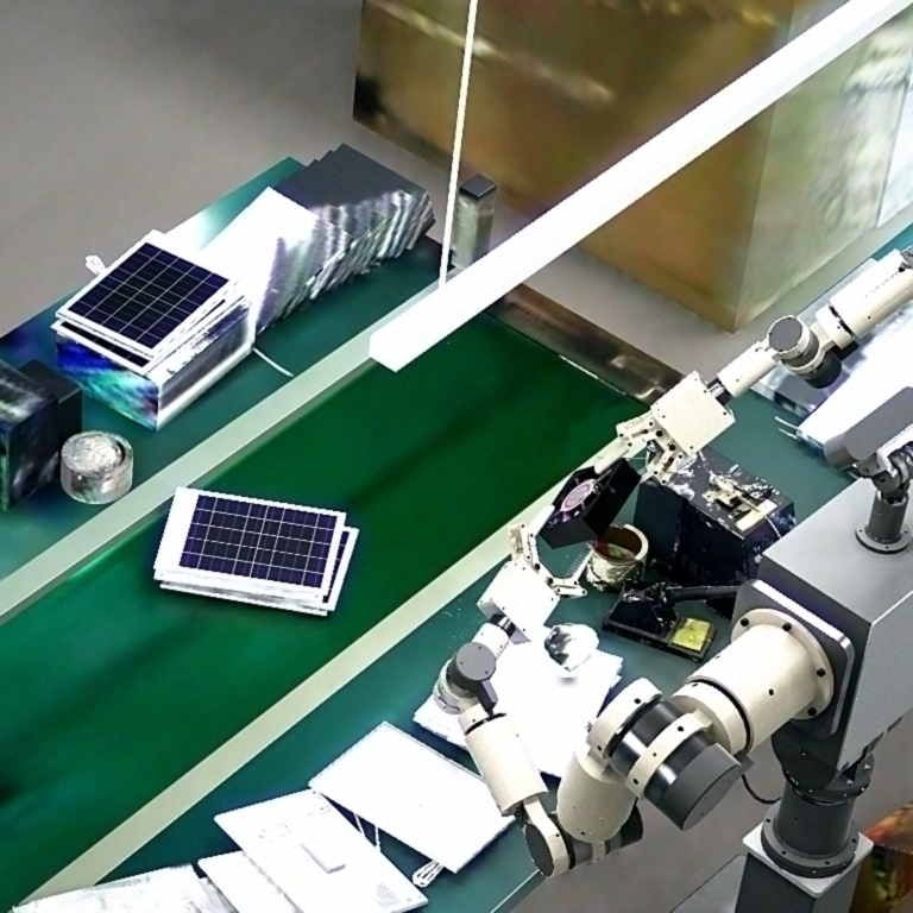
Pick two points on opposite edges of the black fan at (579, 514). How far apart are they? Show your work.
Actual size: about 15.2 cm
Endpoints: (558, 547), (619, 457)
Size in pixels = sqrt((619 - 558)^2 + (547 - 457)^2) = 109 px
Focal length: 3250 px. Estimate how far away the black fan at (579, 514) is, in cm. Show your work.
Distance from the camera = focal length * actual size / size in pixels = 3250 * 15.2 / 109 = 453.2 cm
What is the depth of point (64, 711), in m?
4.556
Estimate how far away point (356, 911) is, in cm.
425.1
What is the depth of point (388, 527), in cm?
490.0
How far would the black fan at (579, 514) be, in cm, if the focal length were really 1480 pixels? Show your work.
Distance from the camera = focal length * actual size / size in pixels = 1480 * 15.2 / 109 = 206.4 cm
